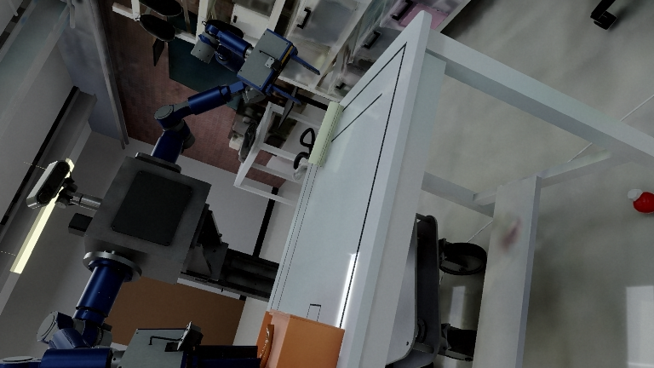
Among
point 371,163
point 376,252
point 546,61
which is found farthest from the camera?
point 546,61

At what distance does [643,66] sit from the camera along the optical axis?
1.24 meters

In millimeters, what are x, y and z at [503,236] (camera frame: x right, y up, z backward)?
(471, -140, -1148)

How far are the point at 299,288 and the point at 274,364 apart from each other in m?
0.31

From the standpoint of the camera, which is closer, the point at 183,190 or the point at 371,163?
the point at 371,163

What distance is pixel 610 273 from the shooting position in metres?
1.12

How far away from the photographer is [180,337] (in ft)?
2.14

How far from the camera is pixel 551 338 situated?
4.001ft

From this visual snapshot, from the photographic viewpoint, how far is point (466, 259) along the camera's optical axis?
1.54 meters

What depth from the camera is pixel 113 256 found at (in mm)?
1148

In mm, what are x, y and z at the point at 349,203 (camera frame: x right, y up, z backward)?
(41, -35, -790)

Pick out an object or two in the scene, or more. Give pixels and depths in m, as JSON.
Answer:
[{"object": "small red toy", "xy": [642, 206], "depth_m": 1.050}]

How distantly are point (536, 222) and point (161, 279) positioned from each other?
42.29 inches

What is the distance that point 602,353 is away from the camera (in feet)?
3.50

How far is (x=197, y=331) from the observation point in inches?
24.08

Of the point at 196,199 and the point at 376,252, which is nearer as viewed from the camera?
the point at 376,252

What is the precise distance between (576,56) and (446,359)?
119.1 centimetres

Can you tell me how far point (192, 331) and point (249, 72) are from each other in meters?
0.74
